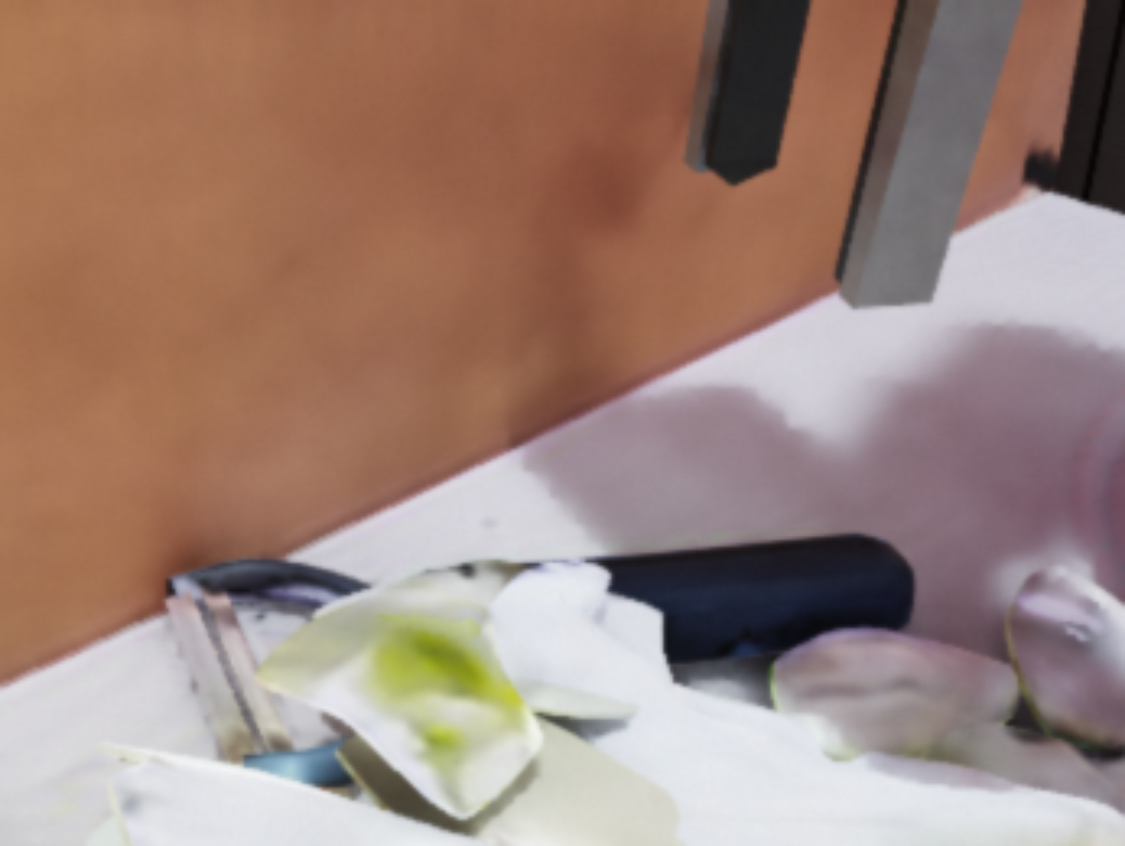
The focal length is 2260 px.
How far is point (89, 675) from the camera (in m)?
0.381
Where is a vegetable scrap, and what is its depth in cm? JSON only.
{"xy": [895, 681], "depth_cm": 37.9}
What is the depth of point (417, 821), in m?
0.302
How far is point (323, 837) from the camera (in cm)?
26.7
